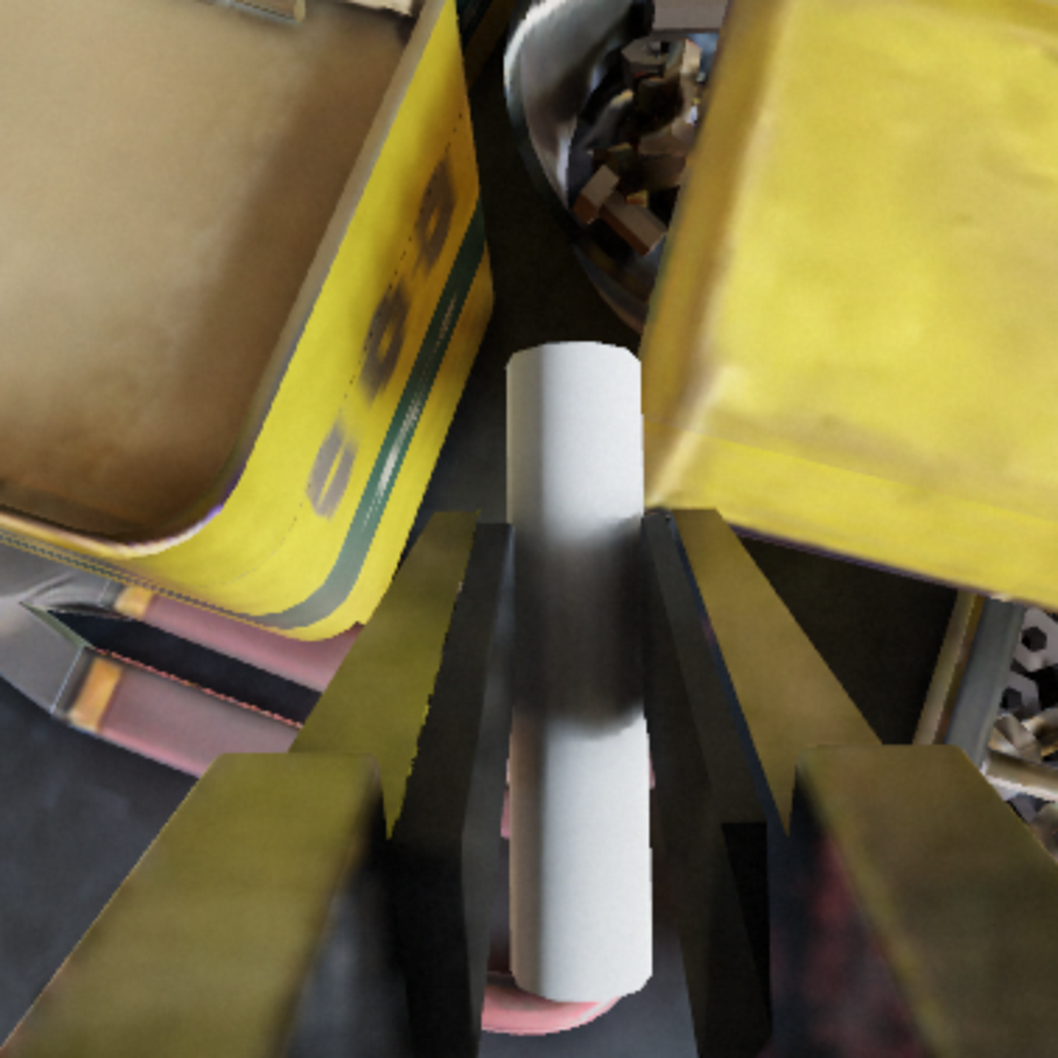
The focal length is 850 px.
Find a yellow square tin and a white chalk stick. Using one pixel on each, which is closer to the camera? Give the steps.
Yellow square tin: at (382, 415), depth ~ 18.4 cm
White chalk stick: at (594, 757), depth ~ 7.0 cm
Compare the depths: 7.0 < 18.4
Closer to the camera: white chalk stick
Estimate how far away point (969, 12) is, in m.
0.116
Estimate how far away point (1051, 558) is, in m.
0.124
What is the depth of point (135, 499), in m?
0.151
